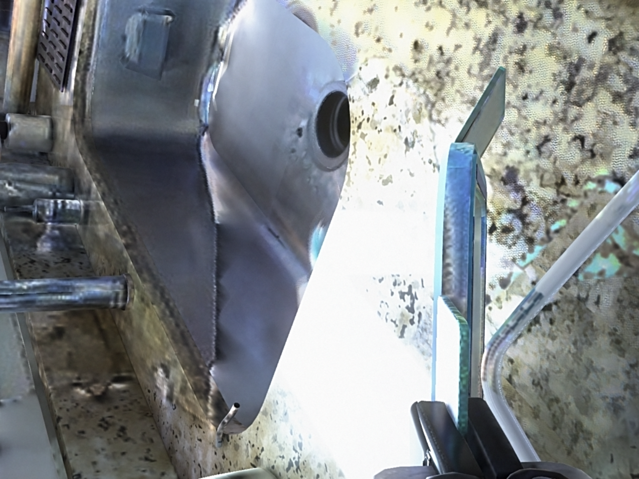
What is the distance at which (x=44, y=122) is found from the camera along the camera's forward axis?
1262mm

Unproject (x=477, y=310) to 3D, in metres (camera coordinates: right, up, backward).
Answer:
(0.071, -0.032, -0.328)

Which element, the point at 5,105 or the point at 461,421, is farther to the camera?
the point at 5,105

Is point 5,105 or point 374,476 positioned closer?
point 374,476

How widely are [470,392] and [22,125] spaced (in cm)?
121.6

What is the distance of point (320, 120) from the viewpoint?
3.260 ft

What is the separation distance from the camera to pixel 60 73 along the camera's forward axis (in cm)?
122.1

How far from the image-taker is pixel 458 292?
0.564 feet

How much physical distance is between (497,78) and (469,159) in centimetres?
3.9

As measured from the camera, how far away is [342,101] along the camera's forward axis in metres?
0.95

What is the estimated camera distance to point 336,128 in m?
0.96

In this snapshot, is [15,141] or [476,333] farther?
[15,141]

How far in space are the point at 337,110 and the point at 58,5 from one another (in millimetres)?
585

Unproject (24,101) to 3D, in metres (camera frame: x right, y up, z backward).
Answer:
(-0.560, 0.262, -1.389)

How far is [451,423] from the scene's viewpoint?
0.490ft

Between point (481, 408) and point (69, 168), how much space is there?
110.9 centimetres

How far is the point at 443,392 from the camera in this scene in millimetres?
163
